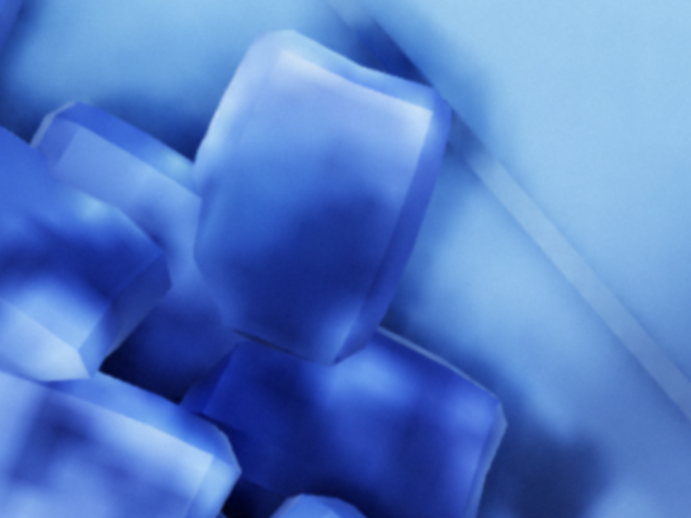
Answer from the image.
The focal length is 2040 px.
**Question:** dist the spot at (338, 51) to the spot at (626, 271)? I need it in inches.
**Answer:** Around 2.3 inches.

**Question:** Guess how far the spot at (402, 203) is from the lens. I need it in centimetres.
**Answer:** Around 30.2 centimetres.

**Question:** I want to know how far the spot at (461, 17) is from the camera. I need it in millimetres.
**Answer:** Around 314 millimetres.

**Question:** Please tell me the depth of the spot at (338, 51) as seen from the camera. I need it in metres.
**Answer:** Around 0.336 metres.

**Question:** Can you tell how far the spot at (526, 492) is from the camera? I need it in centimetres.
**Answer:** Around 32.4 centimetres.

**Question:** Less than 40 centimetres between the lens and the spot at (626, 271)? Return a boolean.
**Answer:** True

